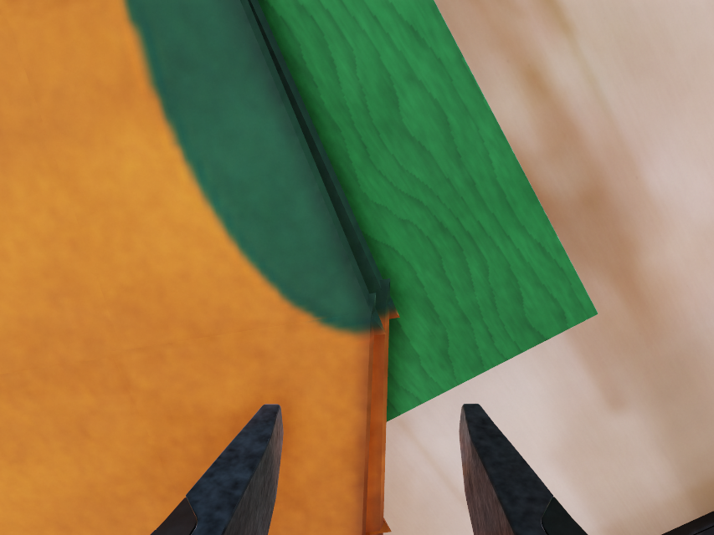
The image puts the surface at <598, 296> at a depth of 24.8 cm.
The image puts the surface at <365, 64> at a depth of 14.0 cm.
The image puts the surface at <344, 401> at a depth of 16.4 cm.
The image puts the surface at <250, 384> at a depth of 16.2 cm.
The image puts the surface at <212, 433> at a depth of 16.9 cm.
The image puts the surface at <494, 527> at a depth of 11.7 cm.
